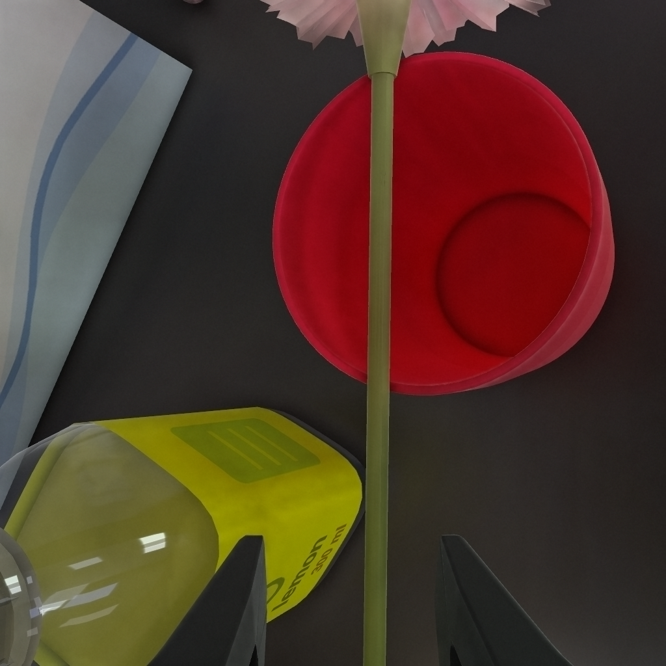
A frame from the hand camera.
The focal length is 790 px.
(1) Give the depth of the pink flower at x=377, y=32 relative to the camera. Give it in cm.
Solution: It's roughly 16.2 centimeters from the lens.
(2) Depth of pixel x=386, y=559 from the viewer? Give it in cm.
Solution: I'd say 16.1 centimeters.
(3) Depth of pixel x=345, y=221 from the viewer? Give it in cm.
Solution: Roughly 20.5 centimeters from the viewpoint.
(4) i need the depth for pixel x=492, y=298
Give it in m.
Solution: Depth: 0.244 meters.
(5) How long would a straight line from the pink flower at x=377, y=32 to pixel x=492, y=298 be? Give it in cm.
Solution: It comes to 10.5 centimeters.
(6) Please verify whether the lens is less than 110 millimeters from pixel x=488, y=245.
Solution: No
